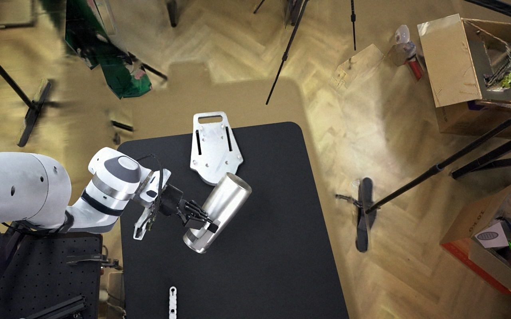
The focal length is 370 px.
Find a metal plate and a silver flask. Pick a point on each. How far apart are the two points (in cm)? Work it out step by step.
Metal plate: at (215, 153), depth ≈ 132.2 cm
Silver flask: at (226, 207), depth ≈ 101.9 cm
Offset across the image ≈ 16.6 cm
Depth offset = 132.2 − 101.9 = 30.3 cm
Total distance = √(offset across the image² + depth offset²) = √(16.6² + 30.3²) = 34.5 cm
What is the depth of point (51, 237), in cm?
110.8
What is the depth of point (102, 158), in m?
0.87
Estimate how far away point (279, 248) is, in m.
1.25
